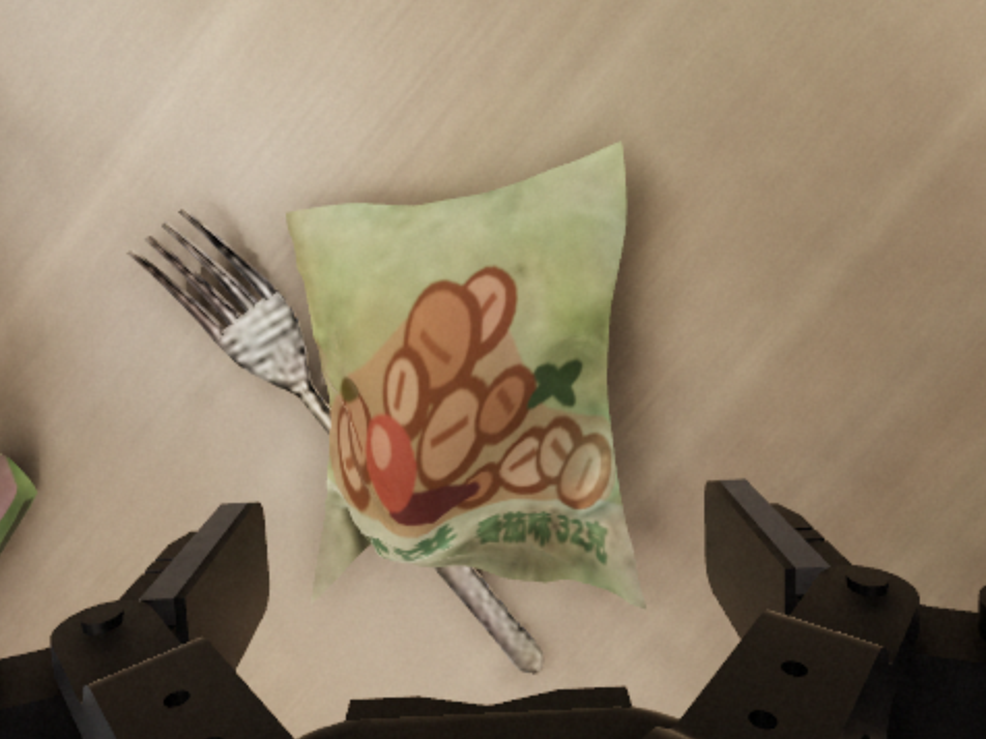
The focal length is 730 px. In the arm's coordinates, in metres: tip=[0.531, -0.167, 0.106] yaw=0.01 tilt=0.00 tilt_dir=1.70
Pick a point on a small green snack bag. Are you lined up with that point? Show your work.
Small green snack bag: pixel (508, 400)
Going straight down, the gripper lands at: (484, 465)
Gap right in the picture: about 0.007 m
Gap up in the picture: about 0.015 m
Picture right, in the arm's axes = (cos(yaw), sin(yaw)) = (cos(0.01), sin(0.01)) = (1.000, 0.010)
Picture up, in the arm's axes = (-sin(yaw), cos(yaw)) = (-0.010, 1.000)
Move = gap right * picture right + gap up * picture up = 0.007 * (1.000, 0.010) + 0.015 * (-0.010, 1.000) = (0.007, 0.015) m
Target = tip + move = (0.531, -0.167) + (0.007, 0.015) = (0.538, -0.152) m
Length of the move = sqrt(0.007^2 + 0.015^2) = 0.017 m
Lined up (within 0.02 m)? 0.017 < 0.02, so yes
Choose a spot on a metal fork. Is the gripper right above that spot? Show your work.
Metal fork: pixel (268, 348)
Going straight down, the gripper lands at: (484, 465)
Gap right in the picture: about -0.061 m
Gap up in the picture: about 0.026 m
Picture right, in the arm's axes = (cos(yaw), sin(yaw)) = (cos(0.01), sin(0.01)) = (1.000, 0.010)
Picture up, in the arm's axes = (-sin(yaw), cos(yaw)) = (-0.010, 1.000)
Move = gap right * picture right + gap up * picture up = -0.061 * (1.000, 0.010) + 0.026 * (-0.010, 1.000) = (-0.061, 0.025) m
Target = tip + move = (0.531, -0.167) + (-0.061, 0.025) = (0.470, -0.142) m
Length of the move = sqrt((-0.061)^2 + 0.025^2) = 0.066 m
Lined up (within 0.02 m)? 0.066 >= 0.02, so no
